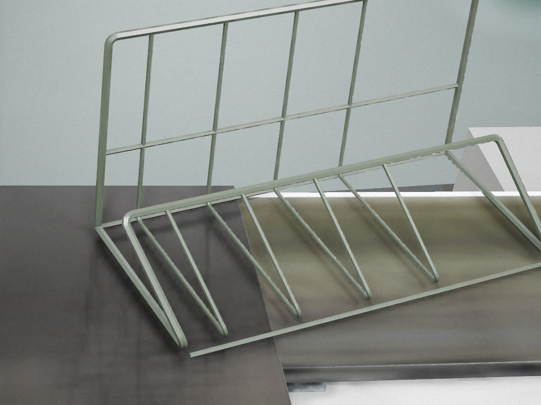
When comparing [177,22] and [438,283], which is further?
[438,283]

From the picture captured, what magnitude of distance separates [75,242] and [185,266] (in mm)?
54

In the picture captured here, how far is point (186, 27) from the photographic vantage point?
0.76 metres

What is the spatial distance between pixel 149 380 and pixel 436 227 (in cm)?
19.0

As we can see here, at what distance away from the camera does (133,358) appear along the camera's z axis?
2.405ft

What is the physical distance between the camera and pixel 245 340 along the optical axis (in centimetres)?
74.4

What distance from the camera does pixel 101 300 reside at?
76.1 cm

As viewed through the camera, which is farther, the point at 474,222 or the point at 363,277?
the point at 474,222

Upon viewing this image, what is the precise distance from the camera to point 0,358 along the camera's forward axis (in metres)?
0.72

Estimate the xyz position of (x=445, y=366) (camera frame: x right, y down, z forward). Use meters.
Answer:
(0.080, 0.075, 0.760)

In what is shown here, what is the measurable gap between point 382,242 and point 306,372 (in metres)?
0.10

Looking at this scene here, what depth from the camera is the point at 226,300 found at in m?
0.77

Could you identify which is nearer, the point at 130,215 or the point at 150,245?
the point at 130,215

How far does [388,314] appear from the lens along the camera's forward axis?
781 mm

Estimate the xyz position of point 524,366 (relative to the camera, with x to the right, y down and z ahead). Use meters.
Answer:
(0.118, 0.076, 0.769)

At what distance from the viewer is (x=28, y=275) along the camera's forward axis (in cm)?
76.8

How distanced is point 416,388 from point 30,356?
0.18m
